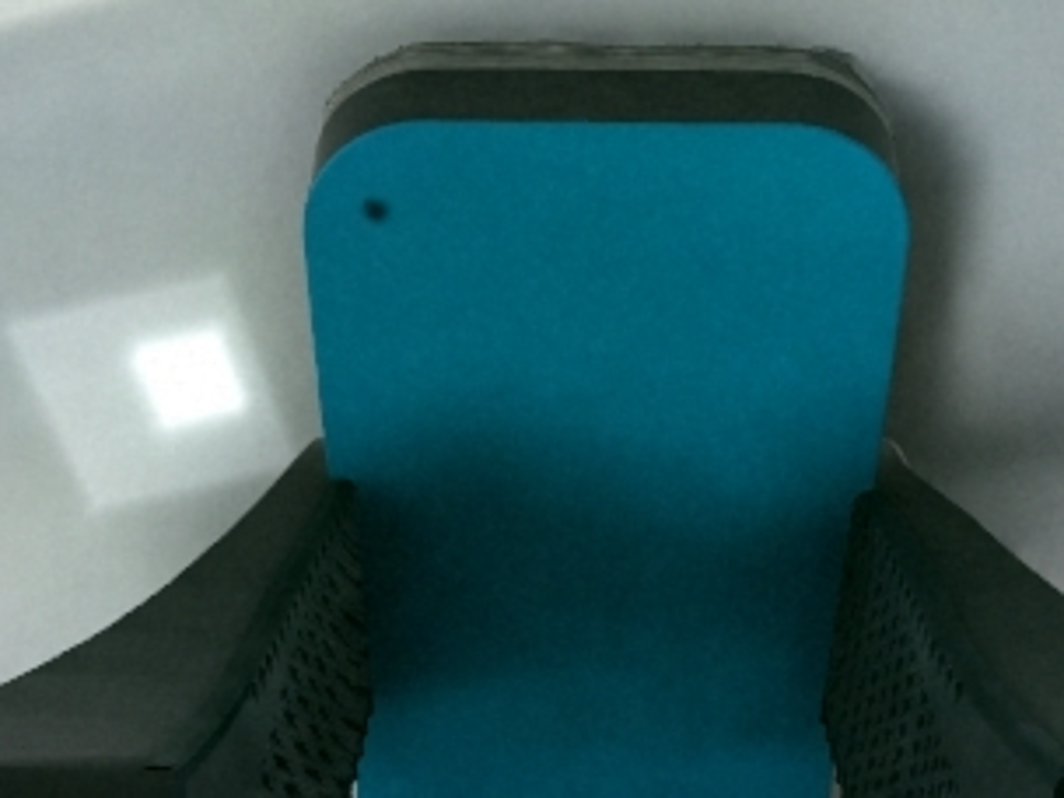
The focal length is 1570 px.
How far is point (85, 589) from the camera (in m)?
0.168
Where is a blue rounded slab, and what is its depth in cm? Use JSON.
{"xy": [509, 337], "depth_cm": 13.1}
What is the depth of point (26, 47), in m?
0.140
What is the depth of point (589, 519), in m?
0.140
